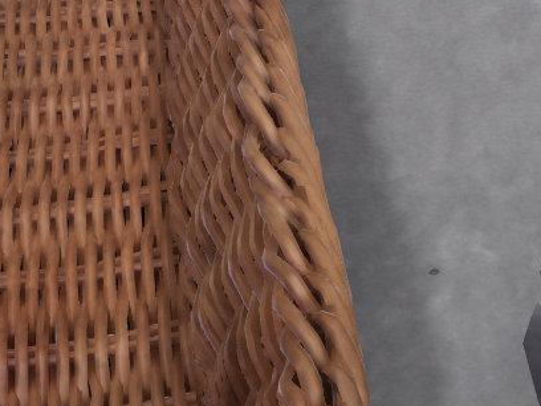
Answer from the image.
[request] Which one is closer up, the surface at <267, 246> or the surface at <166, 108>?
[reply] the surface at <267, 246>
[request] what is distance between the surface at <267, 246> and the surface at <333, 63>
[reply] 0.133 m
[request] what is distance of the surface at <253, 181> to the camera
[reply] 0.206 m
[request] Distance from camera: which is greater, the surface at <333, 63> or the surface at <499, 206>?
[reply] the surface at <333, 63>
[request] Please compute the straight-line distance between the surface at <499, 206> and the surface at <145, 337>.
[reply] 0.108 m
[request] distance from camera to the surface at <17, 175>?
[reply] 0.278 m
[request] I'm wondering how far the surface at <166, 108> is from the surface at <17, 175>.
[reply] 0.049 m
